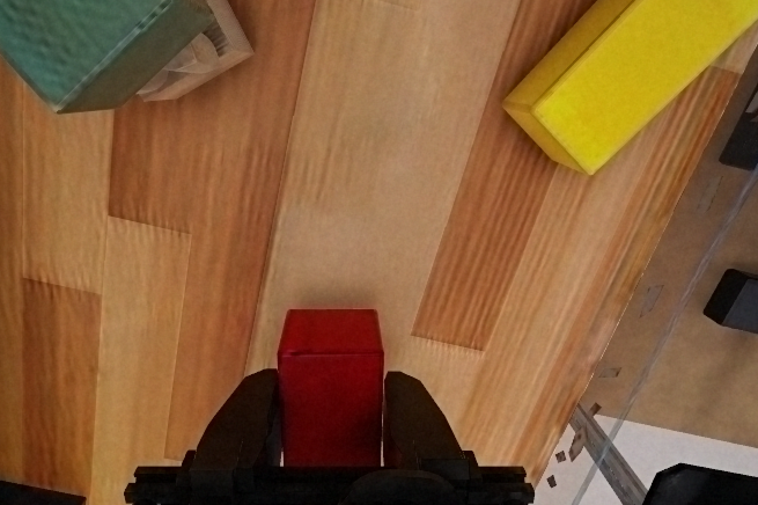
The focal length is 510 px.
Query: Give me the in-plane correction for aiming the gripper at the yellow block located at 654,24. Give it in cm. Use a full sentence.
Result: The sideways and vertical offset from the gripper's axis to the yellow block located at 654,24 is 8.4 cm to the right and 10.8 cm up.
Query: Measured only along the gripper's pointing direction, how far away from the fingertips is the yellow block located at 654,24 in cm? Use a full sentence.
Result: Along the gripper's pointing direction, the yellow block located at 654,24 lies ahead of the fingertips by 0.7 cm.
